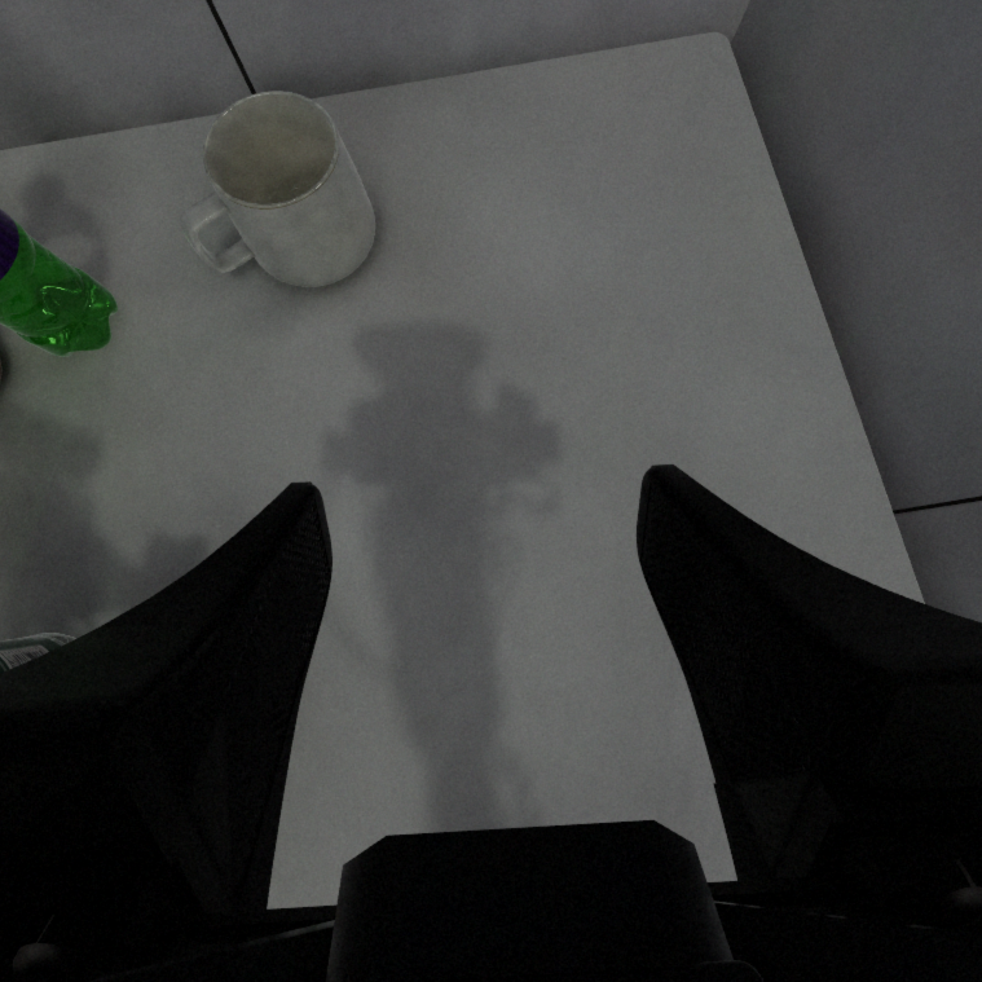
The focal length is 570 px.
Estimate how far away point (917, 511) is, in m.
0.389
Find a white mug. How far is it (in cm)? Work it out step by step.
Pixel: (309, 241)
Edge pixels: (269, 272), (300, 94)
Apparent span = √((300 - 269)² + (272 - 94)²) = 181 px
Real span ≈ 11.3 cm
Distance from the camera = focal length · real span / apparent span = 570 · 11.3 / 181 = 35.6 cm
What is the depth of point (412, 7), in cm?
40.5
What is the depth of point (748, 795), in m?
0.080
